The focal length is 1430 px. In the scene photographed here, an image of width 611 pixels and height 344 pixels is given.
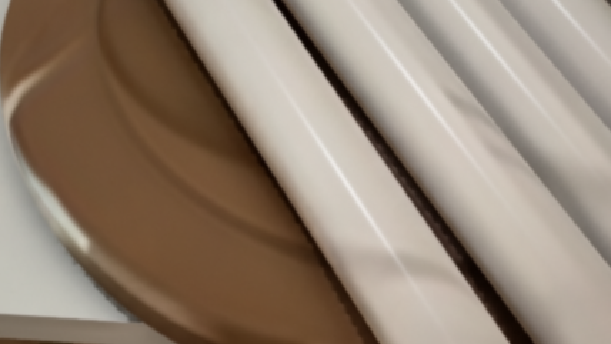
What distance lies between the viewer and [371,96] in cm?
55.8

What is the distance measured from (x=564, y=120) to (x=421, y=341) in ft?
0.377

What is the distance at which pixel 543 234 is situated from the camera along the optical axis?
50.9 centimetres

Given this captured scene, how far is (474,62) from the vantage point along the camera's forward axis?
1.855 ft

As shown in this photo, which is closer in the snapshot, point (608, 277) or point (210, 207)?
point (608, 277)

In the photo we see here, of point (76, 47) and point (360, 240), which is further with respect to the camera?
point (76, 47)

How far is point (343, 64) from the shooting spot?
57.0 centimetres

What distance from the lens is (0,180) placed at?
577mm

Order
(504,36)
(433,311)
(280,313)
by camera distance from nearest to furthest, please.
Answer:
(433,311)
(280,313)
(504,36)

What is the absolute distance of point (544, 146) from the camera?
542 millimetres

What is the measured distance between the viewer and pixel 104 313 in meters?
0.544

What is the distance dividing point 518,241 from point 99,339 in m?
0.166

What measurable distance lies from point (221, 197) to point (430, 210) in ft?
0.265

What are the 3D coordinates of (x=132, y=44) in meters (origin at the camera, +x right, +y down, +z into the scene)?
(-0.072, -0.053, 0.591)

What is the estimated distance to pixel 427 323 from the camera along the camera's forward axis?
0.482m

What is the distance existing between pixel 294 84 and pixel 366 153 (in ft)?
0.131

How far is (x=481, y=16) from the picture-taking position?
0.572 metres

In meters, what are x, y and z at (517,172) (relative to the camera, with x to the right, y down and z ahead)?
(0.078, 0.000, 0.526)

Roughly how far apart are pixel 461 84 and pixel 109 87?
142mm

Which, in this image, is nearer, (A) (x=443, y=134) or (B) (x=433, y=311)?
(B) (x=433, y=311)

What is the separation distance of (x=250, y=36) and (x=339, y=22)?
39 mm

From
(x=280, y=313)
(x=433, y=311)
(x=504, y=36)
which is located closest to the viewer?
(x=433, y=311)

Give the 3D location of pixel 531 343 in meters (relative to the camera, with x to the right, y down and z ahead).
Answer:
(0.084, 0.064, 0.536)
